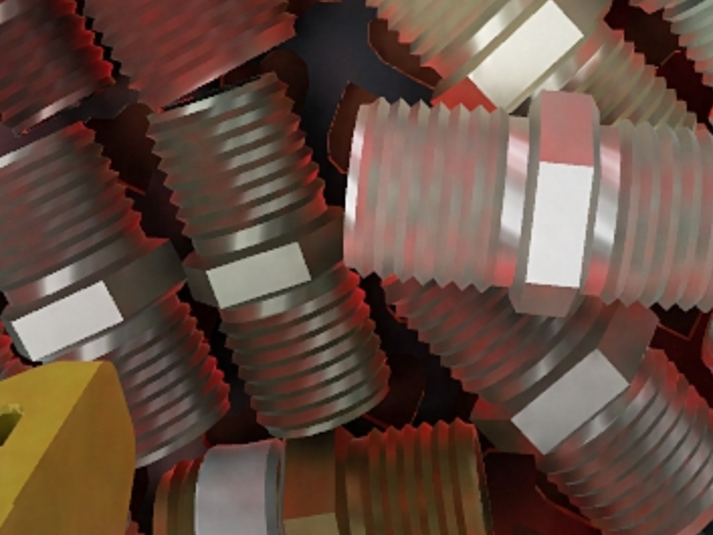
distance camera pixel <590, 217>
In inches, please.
4.8 in
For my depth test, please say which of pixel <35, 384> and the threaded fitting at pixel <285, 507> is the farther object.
the threaded fitting at pixel <285, 507>
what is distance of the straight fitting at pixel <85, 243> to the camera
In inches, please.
6.0 in
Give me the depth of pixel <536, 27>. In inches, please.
5.4 in
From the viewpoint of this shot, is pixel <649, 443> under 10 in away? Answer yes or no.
yes
